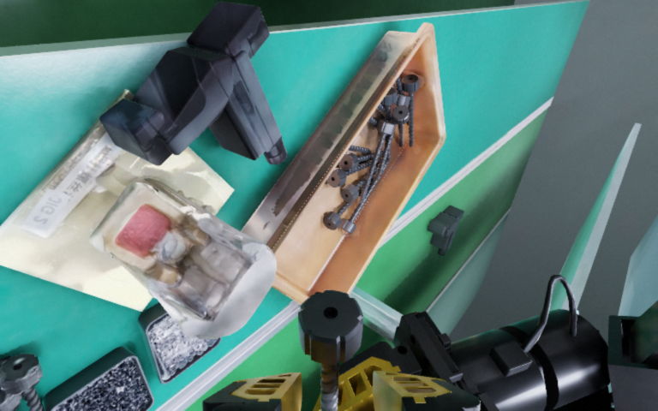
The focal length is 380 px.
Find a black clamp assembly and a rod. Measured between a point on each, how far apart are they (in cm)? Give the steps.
Black clamp assembly: pixel (175, 106), depth ≈ 26.2 cm
Rod: pixel (341, 314), depth ≈ 14.7 cm
Difference in the image plane ≈ 15.7 cm
Depth difference = 26.2 - 14.7 = 11.5 cm
Straight-line distance = sqrt(difference in the image plane^2 + depth difference^2) = sqrt(15.7^2 + 11.5^2) = 19.5 cm
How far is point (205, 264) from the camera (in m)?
0.275
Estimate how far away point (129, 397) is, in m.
0.393
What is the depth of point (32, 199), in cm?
26.0
